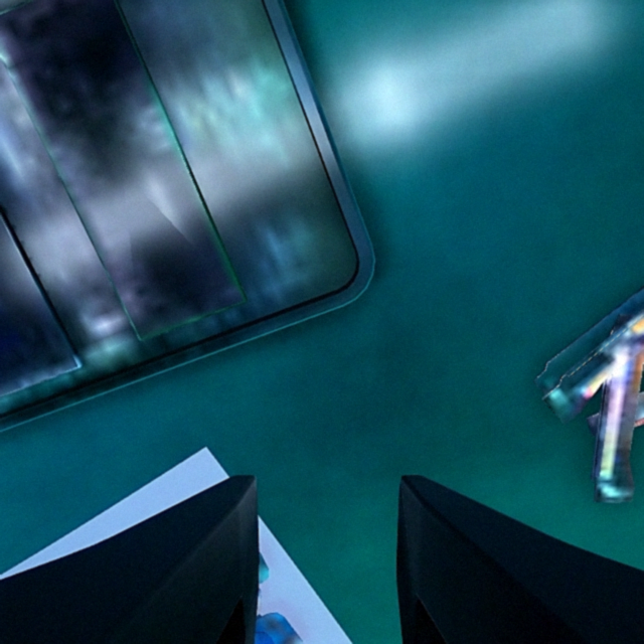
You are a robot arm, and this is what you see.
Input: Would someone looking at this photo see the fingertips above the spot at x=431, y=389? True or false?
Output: False
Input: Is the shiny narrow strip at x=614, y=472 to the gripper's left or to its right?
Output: Right
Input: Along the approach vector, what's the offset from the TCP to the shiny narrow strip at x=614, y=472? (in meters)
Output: Around 0.042 meters
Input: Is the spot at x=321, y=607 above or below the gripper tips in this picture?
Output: Below
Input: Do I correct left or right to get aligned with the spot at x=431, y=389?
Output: Right
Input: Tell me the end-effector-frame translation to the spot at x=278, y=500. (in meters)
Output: Left by 0.009 meters / down by 0.025 meters / forward by 0.045 meters
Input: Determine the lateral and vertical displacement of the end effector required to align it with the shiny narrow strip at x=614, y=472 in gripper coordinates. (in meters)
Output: Right by 0.054 meters / down by 0.017 meters
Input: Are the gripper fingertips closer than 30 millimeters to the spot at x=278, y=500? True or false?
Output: False
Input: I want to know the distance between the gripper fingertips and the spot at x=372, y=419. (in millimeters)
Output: Around 47 millimeters
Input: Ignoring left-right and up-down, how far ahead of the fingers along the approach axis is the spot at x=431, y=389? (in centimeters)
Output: Around 4.5 centimeters
